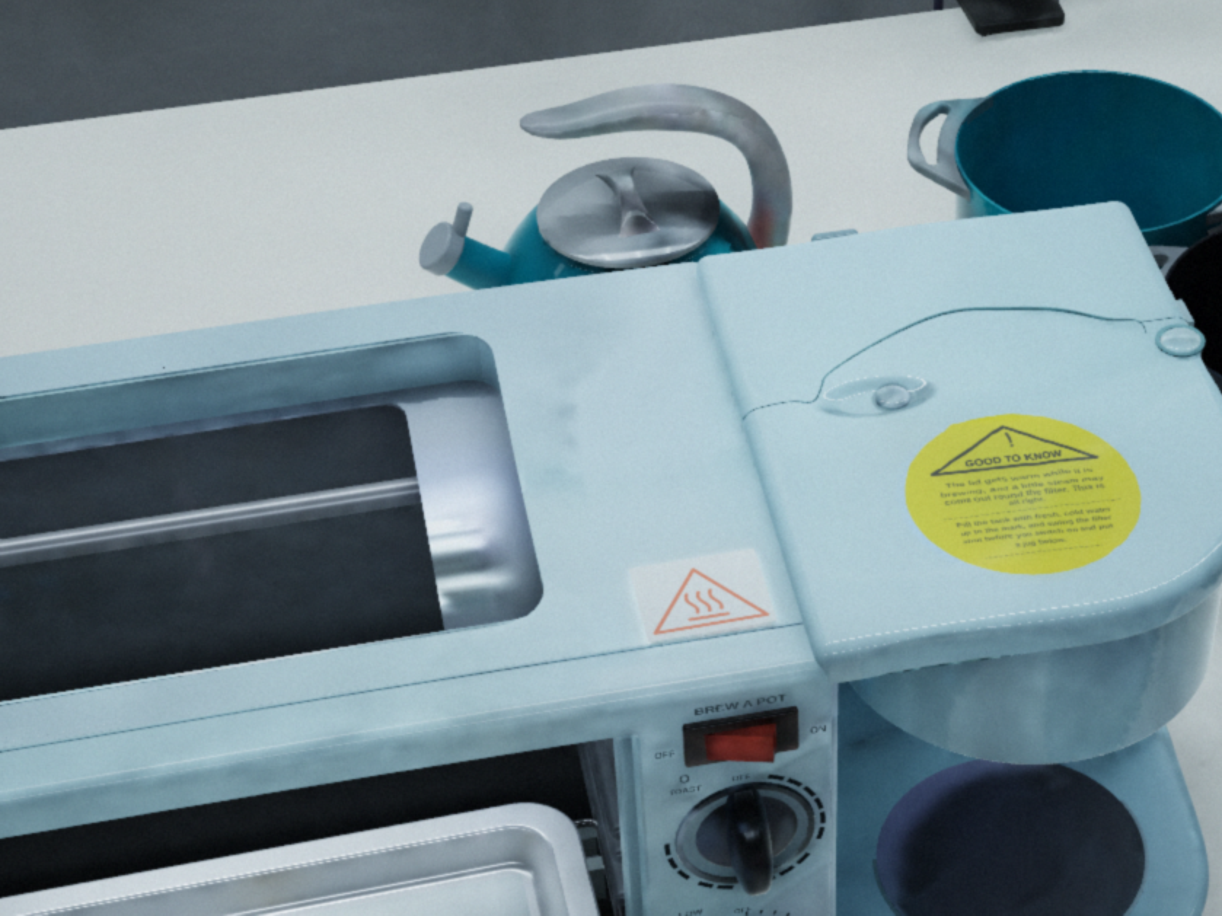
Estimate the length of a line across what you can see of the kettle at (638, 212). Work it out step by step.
Physical size ≈ 7.1 cm
Opposite edges: (535, 212), (719, 212)
Size in pixels = 719 - 535 = 184 px
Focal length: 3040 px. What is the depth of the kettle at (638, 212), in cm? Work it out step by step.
Distance = focal length * physical size / size in pixels = 3040 * 7.1 / 184 = 117.3 cm
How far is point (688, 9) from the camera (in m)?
1.964
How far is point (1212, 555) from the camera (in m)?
0.827
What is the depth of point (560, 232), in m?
1.163
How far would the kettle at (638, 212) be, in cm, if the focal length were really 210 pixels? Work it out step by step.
Distance = focal length * physical size / size in pixels = 210 * 7.1 / 184 = 8.1 cm
